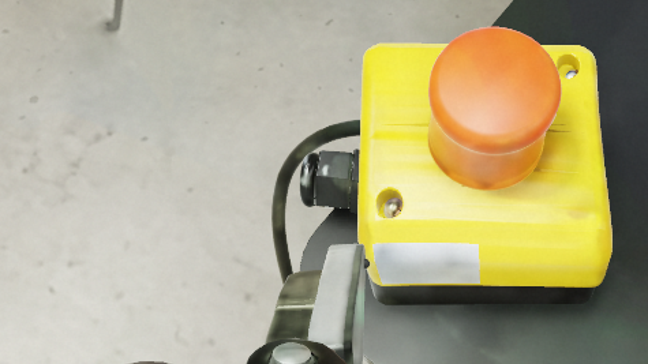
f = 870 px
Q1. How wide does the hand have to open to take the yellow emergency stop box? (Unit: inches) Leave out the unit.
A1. 4.0

